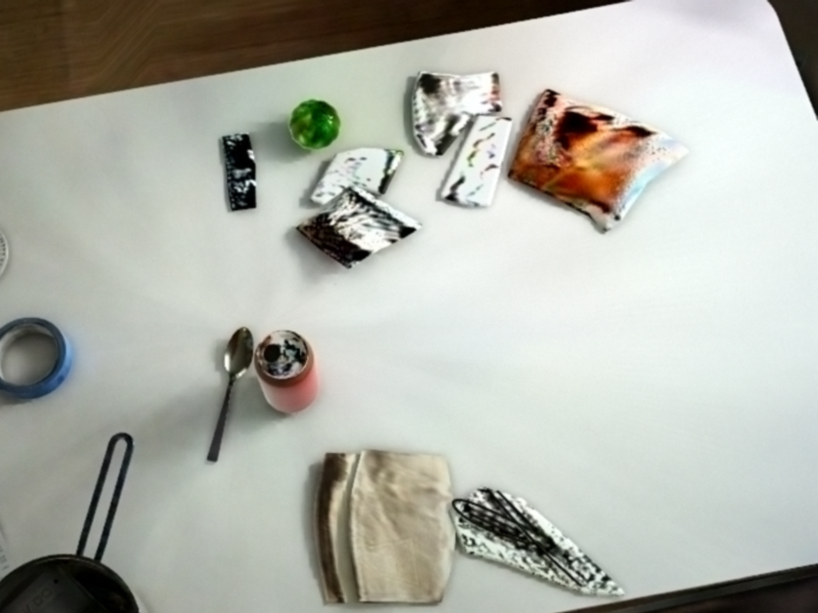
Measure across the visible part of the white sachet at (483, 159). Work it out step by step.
Real span ~ 5.6 cm
Endpoints: (459, 153), (501, 165)
Apparent span = sqrt((501 - 459)**2 + (165 - 153)**2) = 44 px
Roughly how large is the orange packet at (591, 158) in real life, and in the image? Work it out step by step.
Real span ~ 16.9 cm
Endpoints: (527, 123), (643, 187)
Apparent span = sqrt((643 - 527)**2 + (187 - 123)**2) = 132 px
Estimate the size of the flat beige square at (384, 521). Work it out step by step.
Real span ~ 16.9 cm
Endpoints: (384, 450), (384, 603)
Apparent span = 603 - 450 = 153 px
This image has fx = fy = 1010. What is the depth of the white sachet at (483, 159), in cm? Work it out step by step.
Distance from the camera = focal length * real span / apparent span = 1010 * 5.6 / 44 = 128.5 cm
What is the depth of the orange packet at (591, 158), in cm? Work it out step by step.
Distance from the camera = focal length * real span / apparent span = 1010 * 16.9 / 132 = 129.3 cm
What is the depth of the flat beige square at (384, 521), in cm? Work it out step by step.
Distance from the camera = focal length * real span / apparent span = 1010 * 16.9 / 153 = 111.6 cm
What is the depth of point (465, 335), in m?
1.212
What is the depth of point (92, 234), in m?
1.265
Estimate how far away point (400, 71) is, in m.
1.342
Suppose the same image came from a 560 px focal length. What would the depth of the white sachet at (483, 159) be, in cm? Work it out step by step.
Distance from the camera = focal length * real span / apparent span = 560 * 5.6 / 44 = 71.3 cm
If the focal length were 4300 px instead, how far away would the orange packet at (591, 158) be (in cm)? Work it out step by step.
Distance from the camera = focal length * real span / apparent span = 4300 * 16.9 / 132 = 550.5 cm
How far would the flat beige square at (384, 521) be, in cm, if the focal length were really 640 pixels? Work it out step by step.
Distance from the camera = focal length * real span / apparent span = 640 * 16.9 / 153 = 70.7 cm
